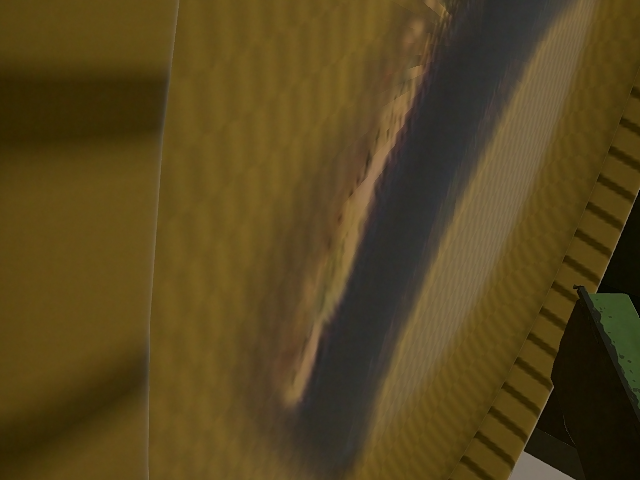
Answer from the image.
How far is the surface at x=295, y=267 from me, looking through this camera, in cm?
around 17 cm
How far is the surface at x=603, y=137 from me, looking through this camera, in cm?
around 39 cm
How far is the surface at x=340, y=59 from me, looking through this camera, in cm?
around 15 cm
How far is the surface at x=246, y=74 from me, looking through this camera, in cm?
around 12 cm
How far is the surface at x=222, y=19 from me, looking through this camera, in cm?
around 11 cm
How far is the surface at x=293, y=97 from me, looking through this camera, in cm?
around 14 cm
